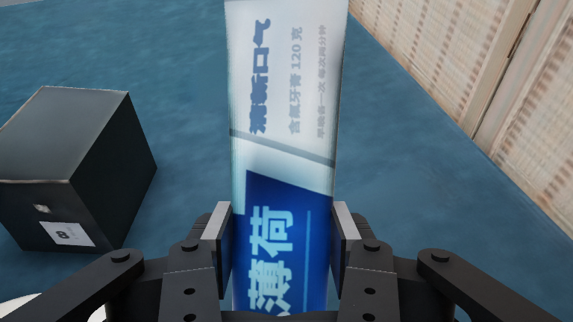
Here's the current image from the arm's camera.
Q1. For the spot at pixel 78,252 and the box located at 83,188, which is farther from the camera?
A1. the spot at pixel 78,252

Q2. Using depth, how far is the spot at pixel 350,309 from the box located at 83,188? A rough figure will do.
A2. 25 centimetres

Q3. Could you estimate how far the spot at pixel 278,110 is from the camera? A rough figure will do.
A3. 14 centimetres

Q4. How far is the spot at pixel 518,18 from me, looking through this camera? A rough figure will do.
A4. 35 centimetres

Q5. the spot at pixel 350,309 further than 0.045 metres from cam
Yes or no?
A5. yes

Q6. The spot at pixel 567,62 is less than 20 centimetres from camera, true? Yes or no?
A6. no

